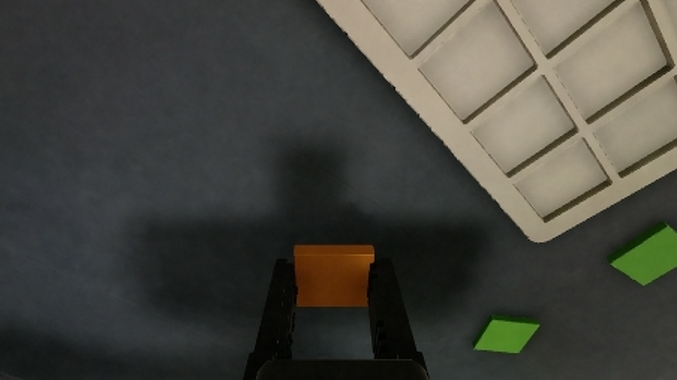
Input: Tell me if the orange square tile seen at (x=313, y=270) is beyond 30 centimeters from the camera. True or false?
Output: false
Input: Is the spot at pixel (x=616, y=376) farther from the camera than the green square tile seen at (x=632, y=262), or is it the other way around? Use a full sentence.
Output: Comparing how far the spot at pixel (x=616, y=376) and the green square tile seen at (x=632, y=262) are from the camera, the farther is the spot at pixel (x=616, y=376).
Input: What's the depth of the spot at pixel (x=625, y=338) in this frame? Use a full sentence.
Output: Seen from the camera, the spot at pixel (x=625, y=338) lies at a depth of 21.2 centimeters.
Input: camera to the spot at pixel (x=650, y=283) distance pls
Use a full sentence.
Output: The estimated depth of the spot at pixel (x=650, y=283) from the camera is 18.8 centimeters.
